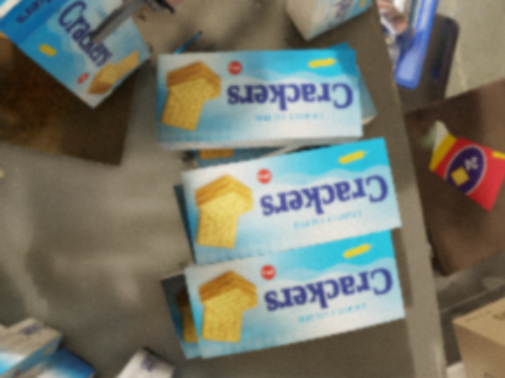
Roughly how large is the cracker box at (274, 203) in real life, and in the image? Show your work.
Actual size ≈ 24.4 cm
Endpoints: (189, 218), (392, 183)
Apparent size = √((392 − 189)² + (218 − 183)²) = 206 px
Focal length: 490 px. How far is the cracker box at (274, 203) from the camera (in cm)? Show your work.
Depth = focal length × actual size ÷ apparent size = 490 × 24.4 ÷ 206 = 58.0 cm
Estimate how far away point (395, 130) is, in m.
0.712
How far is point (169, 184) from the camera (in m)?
0.672
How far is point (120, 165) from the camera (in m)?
0.665
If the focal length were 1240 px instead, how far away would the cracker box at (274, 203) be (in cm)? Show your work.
Depth = focal length × actual size ÷ apparent size = 1240 × 24.4 ÷ 206 = 146.9 cm
